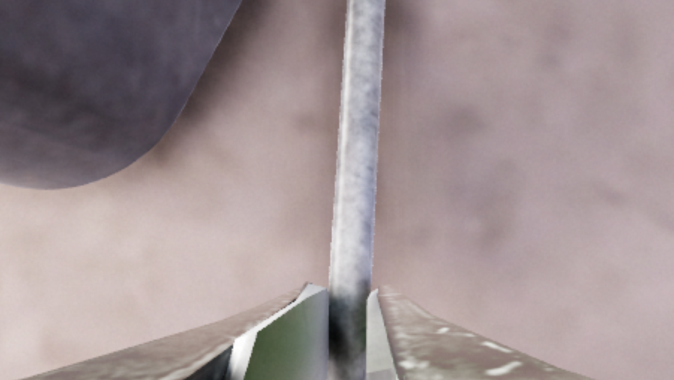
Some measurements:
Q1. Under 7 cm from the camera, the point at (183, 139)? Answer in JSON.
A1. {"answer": false}

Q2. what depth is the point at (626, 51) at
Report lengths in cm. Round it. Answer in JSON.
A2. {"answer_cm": 12}

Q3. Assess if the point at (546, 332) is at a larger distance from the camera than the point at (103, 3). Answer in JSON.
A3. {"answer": true}

